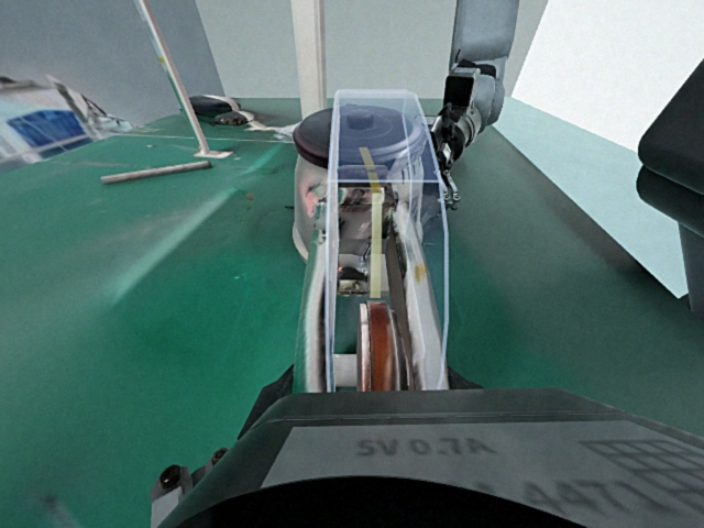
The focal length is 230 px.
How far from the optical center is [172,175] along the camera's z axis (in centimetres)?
56.0

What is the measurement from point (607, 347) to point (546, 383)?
0.309ft

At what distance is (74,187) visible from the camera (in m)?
0.52

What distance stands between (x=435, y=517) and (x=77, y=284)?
480mm

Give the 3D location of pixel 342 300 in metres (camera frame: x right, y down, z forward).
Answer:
(-0.012, 0.047, 0.292)

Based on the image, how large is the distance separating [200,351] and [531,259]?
1.480 ft

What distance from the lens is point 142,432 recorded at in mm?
195

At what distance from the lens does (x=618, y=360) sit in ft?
0.78

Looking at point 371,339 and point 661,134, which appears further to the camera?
point 661,134

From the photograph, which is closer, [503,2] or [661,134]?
[661,134]

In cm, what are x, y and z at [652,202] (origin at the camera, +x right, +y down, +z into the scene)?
(41.0, -8.3, 31.5)

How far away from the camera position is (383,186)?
158 millimetres

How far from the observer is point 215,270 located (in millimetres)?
332

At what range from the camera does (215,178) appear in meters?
0.55

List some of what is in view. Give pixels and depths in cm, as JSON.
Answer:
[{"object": "narrow wheel", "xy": [377, 342], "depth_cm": 11.0}, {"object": "post", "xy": [201, 141], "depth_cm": 62.7}, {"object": "clear plastic cover", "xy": [373, 117], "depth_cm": 12.3}, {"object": "metal bar", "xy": [138, 176], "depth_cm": 53.8}]

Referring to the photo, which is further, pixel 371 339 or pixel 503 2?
pixel 503 2

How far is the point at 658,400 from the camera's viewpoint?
0.691 feet

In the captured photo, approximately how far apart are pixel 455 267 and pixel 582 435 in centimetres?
34.2
